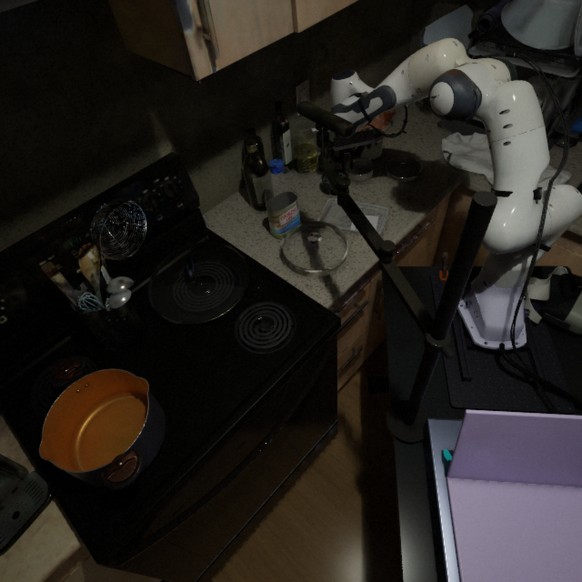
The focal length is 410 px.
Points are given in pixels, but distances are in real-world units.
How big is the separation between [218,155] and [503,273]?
3.213 ft

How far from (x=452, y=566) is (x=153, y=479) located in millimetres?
638

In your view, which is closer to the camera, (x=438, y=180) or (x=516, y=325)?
(x=516, y=325)

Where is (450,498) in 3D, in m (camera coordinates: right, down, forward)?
(0.332, 0.433, 0.862)

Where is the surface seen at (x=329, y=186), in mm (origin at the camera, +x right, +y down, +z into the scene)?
(138, -371, 1477)

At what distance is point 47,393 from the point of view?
3.610 feet

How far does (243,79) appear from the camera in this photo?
1.357m

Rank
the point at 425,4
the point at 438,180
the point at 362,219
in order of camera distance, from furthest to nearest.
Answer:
the point at 425,4, the point at 438,180, the point at 362,219

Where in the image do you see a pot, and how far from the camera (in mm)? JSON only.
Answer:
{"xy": [122, 416], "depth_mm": 1001}

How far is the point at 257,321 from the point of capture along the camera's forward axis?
119.2cm

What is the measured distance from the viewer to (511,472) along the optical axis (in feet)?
2.781

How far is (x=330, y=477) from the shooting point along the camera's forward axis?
174.1 centimetres

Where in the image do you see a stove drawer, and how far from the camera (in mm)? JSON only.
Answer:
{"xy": [219, 563], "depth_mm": 1472}

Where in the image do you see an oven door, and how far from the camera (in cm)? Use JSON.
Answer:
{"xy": [190, 544], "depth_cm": 115.9}

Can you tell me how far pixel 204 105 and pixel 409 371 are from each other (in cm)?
101.7

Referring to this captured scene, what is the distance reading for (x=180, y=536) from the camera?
107.8cm

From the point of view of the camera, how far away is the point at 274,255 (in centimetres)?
136.7

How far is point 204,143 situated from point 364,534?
1.558 metres

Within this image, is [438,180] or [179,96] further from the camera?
[438,180]

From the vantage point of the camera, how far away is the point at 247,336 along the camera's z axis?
44.07 inches
